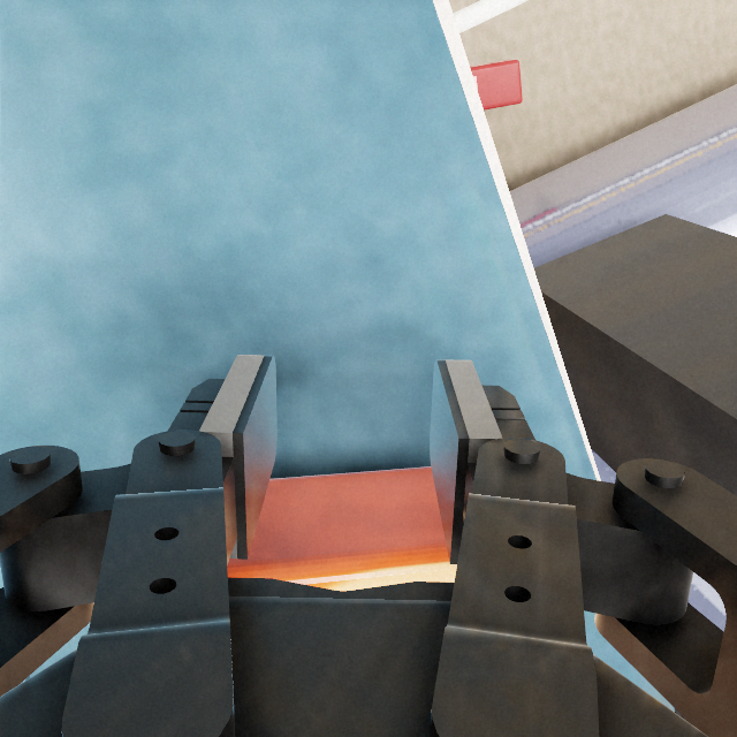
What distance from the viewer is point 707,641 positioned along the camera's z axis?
10.8 cm

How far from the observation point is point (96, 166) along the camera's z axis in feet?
0.53

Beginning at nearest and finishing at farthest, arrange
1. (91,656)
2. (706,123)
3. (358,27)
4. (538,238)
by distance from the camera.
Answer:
1. (91,656)
2. (358,27)
3. (538,238)
4. (706,123)

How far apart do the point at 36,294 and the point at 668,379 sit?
0.39m

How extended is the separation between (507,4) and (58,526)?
0.87 meters

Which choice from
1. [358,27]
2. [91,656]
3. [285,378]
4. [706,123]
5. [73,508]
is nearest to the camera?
[91,656]

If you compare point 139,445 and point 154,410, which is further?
point 154,410

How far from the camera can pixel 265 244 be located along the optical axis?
17.5 cm

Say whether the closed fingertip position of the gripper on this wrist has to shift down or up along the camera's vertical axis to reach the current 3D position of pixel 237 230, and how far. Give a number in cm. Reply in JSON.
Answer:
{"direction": "up", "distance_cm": 3.8}

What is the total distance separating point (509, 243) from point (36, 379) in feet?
0.35

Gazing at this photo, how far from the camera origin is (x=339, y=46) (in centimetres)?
16.4

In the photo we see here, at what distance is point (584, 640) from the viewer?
7.1 cm

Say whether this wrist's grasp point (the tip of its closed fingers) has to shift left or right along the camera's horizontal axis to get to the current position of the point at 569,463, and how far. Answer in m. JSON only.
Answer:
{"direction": "right", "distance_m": 0.054}

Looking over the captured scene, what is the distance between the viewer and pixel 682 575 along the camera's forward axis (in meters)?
0.11

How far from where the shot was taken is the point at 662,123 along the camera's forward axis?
857mm

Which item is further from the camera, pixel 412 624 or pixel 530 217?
pixel 530 217

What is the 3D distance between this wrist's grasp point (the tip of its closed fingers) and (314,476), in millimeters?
42

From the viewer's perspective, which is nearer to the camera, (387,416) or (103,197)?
(103,197)

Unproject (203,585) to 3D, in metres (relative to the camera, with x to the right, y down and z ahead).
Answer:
(-0.016, 0.020, 0.077)

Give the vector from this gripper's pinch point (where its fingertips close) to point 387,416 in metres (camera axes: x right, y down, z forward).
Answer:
(0.007, 0.002, 0.041)

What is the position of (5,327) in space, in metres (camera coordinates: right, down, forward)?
(-0.075, -0.008, 0.169)

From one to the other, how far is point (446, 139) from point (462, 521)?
87 mm

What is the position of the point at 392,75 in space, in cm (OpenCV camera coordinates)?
(0.5, -6.0, 16.8)

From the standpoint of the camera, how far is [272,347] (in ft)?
0.60

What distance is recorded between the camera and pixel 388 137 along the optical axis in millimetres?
172

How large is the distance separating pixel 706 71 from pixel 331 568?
0.95 m

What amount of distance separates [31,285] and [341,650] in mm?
120
